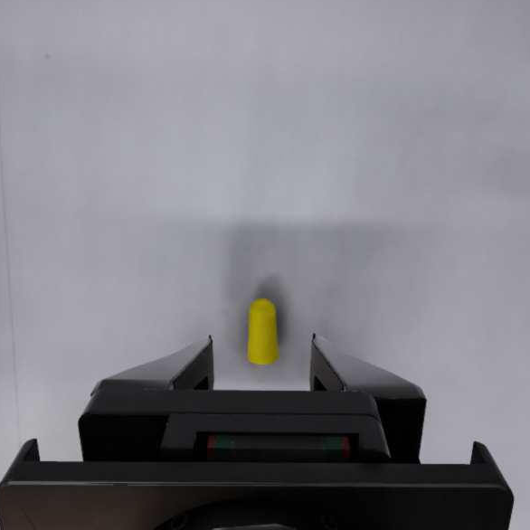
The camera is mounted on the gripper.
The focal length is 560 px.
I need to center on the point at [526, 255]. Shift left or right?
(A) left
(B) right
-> B
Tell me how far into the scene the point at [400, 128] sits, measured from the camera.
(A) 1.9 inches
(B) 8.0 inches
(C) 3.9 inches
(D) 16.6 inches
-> B
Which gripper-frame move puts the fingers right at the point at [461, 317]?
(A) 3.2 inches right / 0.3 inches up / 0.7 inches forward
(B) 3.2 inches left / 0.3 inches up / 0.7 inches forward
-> A
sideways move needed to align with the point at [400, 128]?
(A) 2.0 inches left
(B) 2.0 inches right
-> B
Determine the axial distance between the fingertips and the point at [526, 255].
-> 0.7 inches
